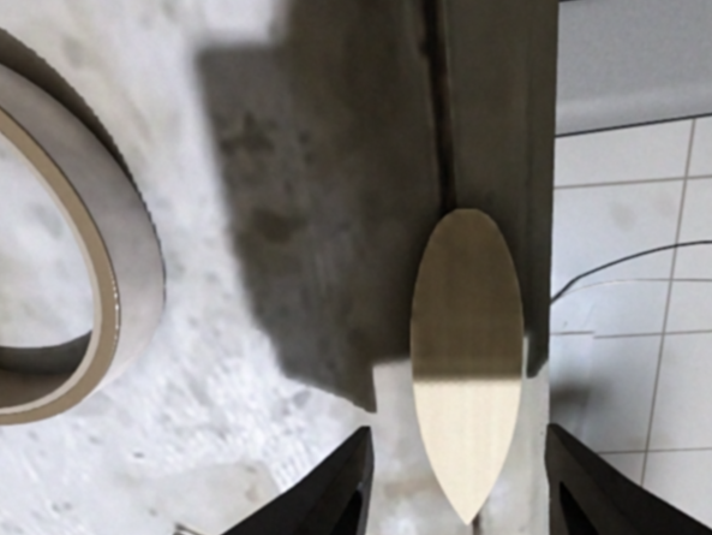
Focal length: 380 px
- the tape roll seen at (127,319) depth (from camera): 11 centimeters.
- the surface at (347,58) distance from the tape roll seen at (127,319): 8 centimeters.
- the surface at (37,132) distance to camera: 10 centimeters.
